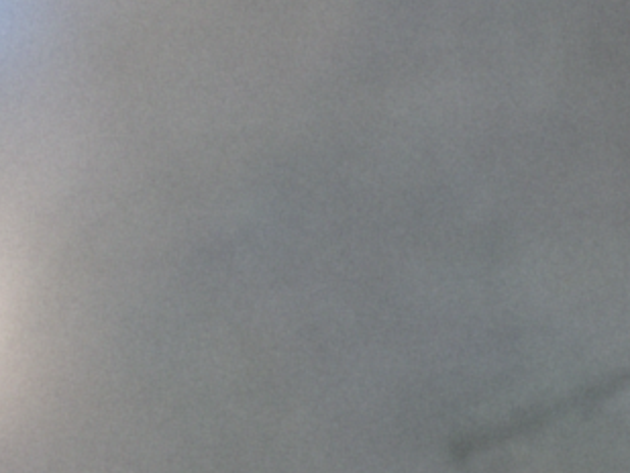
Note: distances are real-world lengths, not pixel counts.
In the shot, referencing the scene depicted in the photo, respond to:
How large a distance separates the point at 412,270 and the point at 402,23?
33 mm

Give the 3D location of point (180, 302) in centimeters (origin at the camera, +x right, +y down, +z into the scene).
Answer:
(-1.8, 0.9, 18.5)

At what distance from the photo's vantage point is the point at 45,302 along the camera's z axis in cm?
18.7

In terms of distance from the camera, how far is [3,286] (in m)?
0.187

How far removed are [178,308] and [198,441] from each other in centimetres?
2.0

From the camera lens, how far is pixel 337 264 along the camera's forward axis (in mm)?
180

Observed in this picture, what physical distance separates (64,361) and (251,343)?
2.6cm

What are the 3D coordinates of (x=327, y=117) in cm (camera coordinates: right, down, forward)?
(0.2, -1.5, 17.4)

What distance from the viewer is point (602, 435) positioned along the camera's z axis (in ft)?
0.607

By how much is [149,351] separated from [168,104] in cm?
3.5

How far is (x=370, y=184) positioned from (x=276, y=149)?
13 millimetres

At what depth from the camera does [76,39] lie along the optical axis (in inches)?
6.85

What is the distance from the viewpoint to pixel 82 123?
0.583ft

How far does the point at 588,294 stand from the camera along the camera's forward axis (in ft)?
0.583

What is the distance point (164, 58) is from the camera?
0.173 m

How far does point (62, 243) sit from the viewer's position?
0.604 feet

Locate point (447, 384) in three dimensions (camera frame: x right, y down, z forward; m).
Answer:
(0.018, 0.020, 0.185)

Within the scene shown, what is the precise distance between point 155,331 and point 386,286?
32 millimetres
